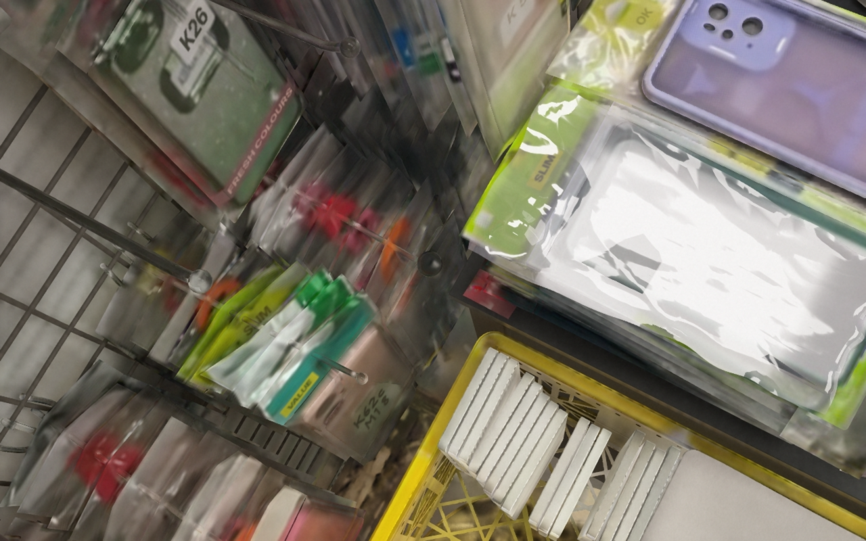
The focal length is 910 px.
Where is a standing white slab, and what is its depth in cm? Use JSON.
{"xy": [549, 520], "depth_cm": 55.5}
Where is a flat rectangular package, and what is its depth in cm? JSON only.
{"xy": [584, 216], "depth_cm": 49.0}
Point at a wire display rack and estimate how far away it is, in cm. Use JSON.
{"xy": [114, 260], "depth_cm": 61.1}
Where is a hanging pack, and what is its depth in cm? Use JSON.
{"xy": [181, 68], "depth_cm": 45.0}
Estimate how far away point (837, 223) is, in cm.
47.0
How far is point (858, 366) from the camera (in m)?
0.46
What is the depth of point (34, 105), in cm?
46.7
